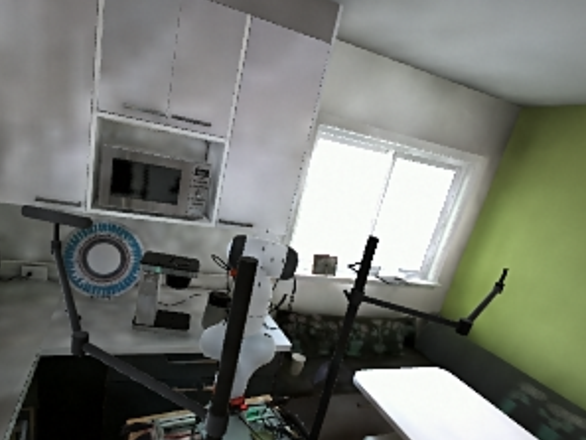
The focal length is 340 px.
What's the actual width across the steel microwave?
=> 0.27 m
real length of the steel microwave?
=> 0.48 m
